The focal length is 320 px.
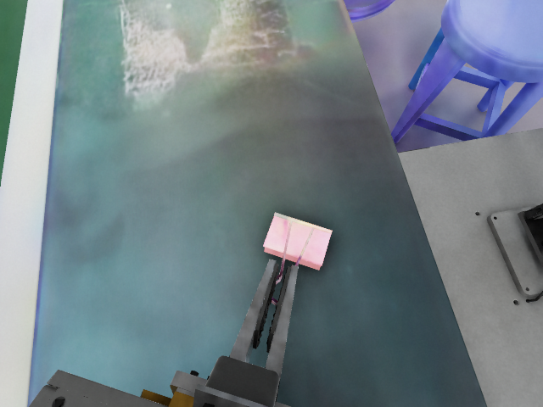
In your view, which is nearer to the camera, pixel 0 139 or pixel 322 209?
pixel 322 209

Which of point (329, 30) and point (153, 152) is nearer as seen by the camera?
point (153, 152)

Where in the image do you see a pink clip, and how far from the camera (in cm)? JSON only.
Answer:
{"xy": [309, 250], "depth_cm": 21.9}

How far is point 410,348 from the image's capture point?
0.213m

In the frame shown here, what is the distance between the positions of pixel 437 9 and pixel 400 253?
152.8cm

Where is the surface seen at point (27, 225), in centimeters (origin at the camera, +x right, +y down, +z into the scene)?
(-19.4, 1.7, 25.3)

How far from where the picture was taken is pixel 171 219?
252 mm

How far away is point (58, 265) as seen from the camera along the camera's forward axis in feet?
0.792

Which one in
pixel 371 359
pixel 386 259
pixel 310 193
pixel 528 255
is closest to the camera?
pixel 371 359

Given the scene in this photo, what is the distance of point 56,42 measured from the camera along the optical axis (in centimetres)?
32.3

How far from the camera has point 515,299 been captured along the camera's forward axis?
0.627 metres

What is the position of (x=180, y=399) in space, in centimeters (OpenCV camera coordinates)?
(-3.8, 8.1, 13.1)

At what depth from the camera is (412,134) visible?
3.719 feet

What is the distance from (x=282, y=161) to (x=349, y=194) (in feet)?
0.201

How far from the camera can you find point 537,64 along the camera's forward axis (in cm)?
68.3

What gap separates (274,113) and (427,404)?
0.244 m

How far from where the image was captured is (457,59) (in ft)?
2.499

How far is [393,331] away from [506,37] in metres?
0.796
